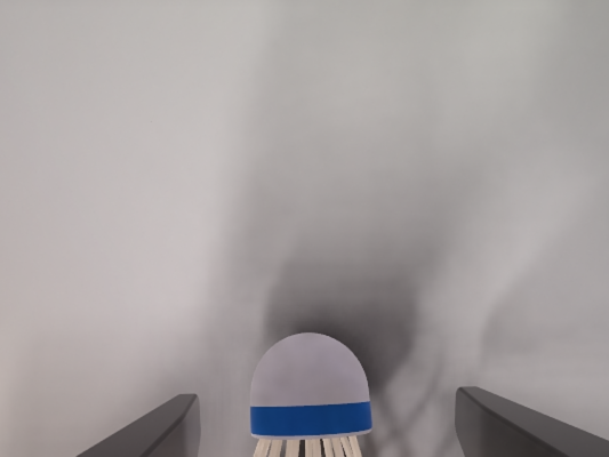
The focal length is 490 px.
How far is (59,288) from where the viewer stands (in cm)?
13.1

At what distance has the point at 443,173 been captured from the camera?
0.127m

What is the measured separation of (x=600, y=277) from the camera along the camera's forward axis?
12.3 centimetres

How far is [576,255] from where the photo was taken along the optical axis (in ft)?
0.406

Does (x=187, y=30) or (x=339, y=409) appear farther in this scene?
(x=187, y=30)

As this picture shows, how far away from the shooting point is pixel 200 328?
0.419 feet

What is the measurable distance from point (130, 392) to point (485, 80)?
12.2 cm

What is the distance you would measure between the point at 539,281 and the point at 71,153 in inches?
5.01

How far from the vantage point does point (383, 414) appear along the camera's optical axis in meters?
0.123

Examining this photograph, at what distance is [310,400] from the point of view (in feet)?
0.322

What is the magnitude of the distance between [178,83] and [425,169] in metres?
0.070

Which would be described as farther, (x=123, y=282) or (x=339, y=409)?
(x=123, y=282)

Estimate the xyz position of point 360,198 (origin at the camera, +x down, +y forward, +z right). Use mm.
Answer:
(-8, 128, 14)

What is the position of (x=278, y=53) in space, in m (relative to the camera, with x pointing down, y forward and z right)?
(-0.047, 0.132, -0.007)

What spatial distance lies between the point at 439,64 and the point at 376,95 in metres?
0.018

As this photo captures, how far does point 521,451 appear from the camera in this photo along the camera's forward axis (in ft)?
0.261

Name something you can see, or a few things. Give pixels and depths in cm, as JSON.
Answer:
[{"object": "shuttlecock", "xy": [291, 393], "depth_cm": 9.9}]

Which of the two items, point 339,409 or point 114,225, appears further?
point 114,225
